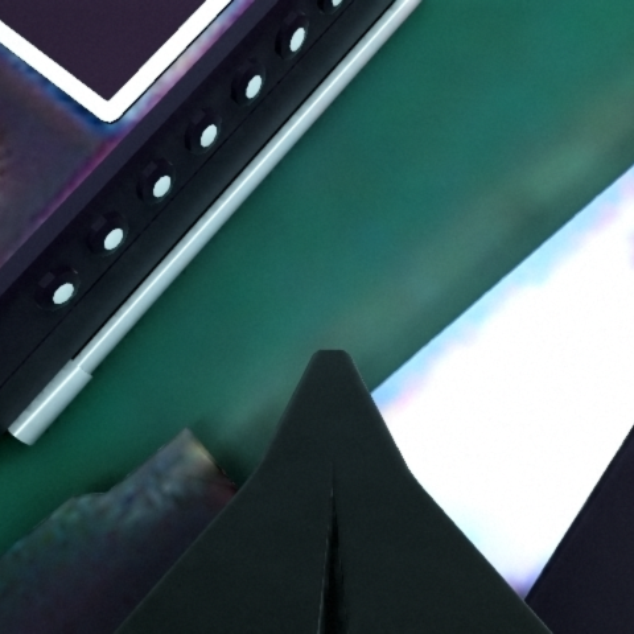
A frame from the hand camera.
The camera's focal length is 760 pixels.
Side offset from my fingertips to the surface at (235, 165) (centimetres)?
My estimate is 1.6 cm to the left.
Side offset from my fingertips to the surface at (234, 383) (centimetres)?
My estimate is 1.6 cm to the left.
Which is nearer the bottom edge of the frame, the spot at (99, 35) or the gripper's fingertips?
The gripper's fingertips are nearer the bottom of the frame than the spot at (99, 35).
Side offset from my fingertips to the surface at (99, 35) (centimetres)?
My estimate is 3.2 cm to the left.
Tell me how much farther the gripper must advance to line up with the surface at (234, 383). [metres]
Estimated 0.013 m.
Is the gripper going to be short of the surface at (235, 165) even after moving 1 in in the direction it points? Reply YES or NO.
YES.
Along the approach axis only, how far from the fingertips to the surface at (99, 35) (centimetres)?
The surface at (99, 35) is 2.7 cm ahead.
